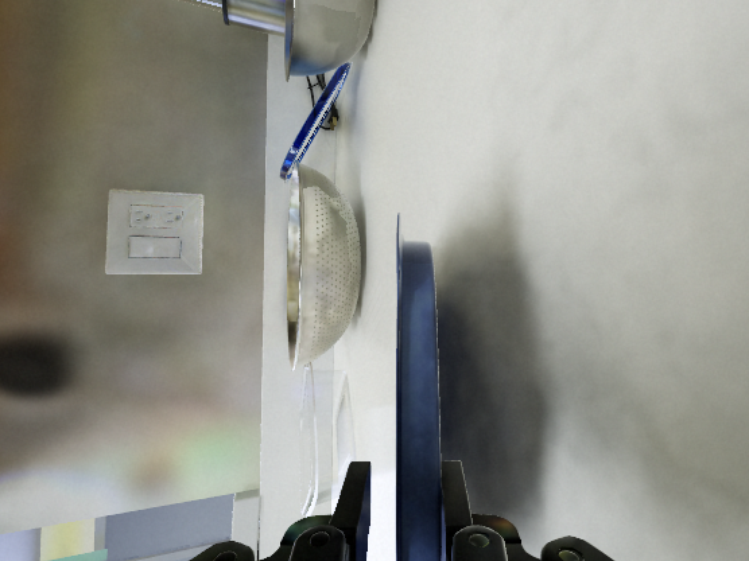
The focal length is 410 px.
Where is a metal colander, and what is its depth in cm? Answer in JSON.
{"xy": [309, 287], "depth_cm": 41.8}
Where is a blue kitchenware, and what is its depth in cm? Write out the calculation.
Location: (410, 357)
Endpoints: (396, 390), (439, 390)
Size in the image = 439 − 396 = 43 px
Actual size ≈ 1.3 cm
Distance = focal length × actual size / size in the image = 410 × 1.3 / 43 = 12.4 cm
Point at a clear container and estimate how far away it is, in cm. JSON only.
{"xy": [317, 437], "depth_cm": 49.0}
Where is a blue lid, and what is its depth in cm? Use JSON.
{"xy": [333, 86], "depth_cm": 49.8}
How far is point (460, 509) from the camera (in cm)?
11.1
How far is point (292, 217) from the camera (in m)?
0.64
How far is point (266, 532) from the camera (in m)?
0.64
